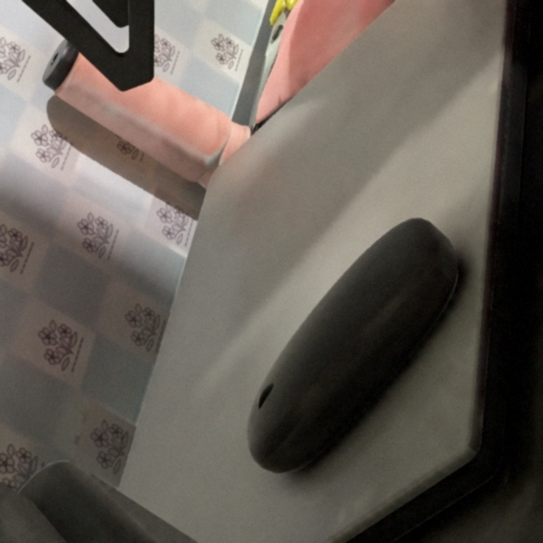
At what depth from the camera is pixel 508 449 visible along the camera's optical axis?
1.734 feet

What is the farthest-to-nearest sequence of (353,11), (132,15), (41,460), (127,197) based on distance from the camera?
(127,197) → (353,11) → (41,460) → (132,15)

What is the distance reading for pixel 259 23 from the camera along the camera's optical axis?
1.11 m

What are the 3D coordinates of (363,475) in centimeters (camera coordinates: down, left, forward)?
(7.0, -3.2, 55.5)

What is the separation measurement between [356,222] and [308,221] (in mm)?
54

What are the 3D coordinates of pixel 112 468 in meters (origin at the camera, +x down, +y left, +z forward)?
(0.099, 0.080, 0.815)

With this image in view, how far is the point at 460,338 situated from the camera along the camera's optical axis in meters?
0.55

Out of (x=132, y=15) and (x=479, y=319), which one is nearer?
(x=479, y=319)

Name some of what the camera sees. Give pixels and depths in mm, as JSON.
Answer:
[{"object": "black computer mouse", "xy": [284, 437], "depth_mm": 583}]

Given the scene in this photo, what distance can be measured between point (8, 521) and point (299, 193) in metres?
0.40

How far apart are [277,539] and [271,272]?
0.19 meters

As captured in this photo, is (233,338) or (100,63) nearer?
(100,63)

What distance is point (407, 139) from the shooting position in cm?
70.3

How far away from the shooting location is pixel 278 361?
615 millimetres

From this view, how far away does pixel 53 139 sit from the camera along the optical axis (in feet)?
3.05

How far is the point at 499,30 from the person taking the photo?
68.9 cm

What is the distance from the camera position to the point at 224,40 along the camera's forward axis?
3.541 ft

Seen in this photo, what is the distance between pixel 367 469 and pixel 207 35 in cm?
56.8
